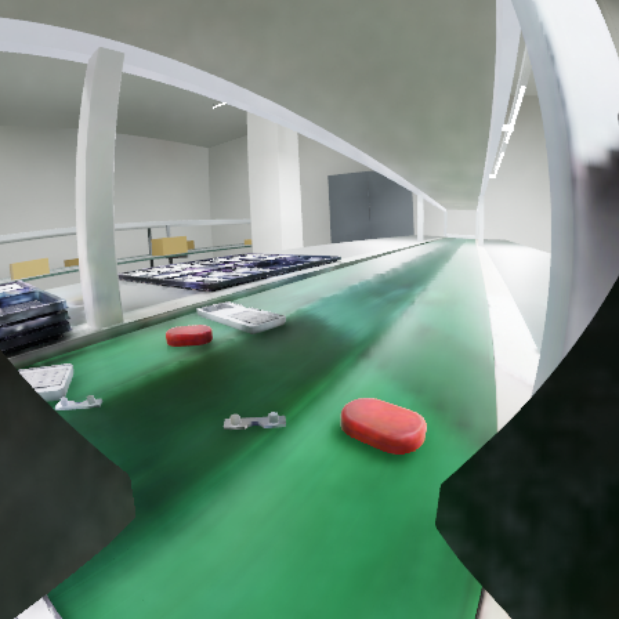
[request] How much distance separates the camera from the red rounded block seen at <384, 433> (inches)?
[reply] 6.6 in
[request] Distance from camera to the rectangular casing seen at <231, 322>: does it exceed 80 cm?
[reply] no
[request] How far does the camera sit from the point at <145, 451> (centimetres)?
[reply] 16.5 cm
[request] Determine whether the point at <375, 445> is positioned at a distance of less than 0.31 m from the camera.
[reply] yes
